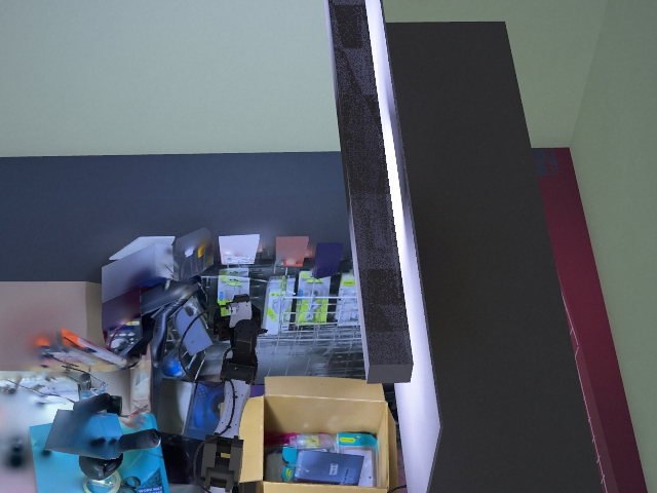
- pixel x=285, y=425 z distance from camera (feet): 13.7
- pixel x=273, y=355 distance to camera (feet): 14.3
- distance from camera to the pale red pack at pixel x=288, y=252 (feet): 13.2
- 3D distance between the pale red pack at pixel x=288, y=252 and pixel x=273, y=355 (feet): 1.5
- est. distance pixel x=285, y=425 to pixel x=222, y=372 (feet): 0.9
